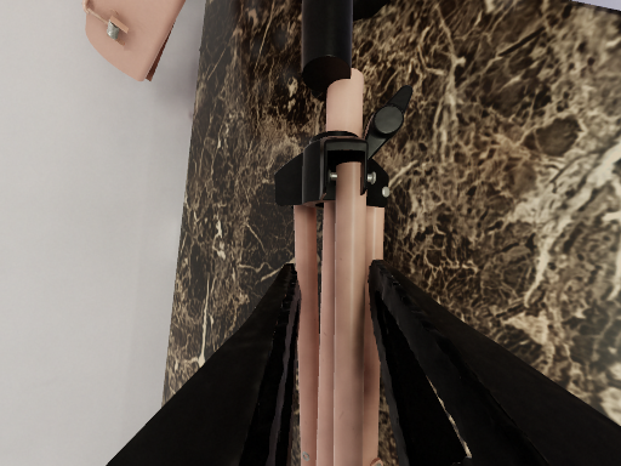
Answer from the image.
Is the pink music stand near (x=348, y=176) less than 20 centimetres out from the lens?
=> yep
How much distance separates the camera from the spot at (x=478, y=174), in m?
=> Somewhere near 0.112 metres.
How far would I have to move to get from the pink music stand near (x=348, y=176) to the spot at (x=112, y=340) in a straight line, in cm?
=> Best guess: 38.3 centimetres.
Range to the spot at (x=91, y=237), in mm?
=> Depth: 255 millimetres.
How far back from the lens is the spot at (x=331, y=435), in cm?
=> 10.4 centimetres or so.
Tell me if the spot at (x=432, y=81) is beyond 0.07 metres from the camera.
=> yep
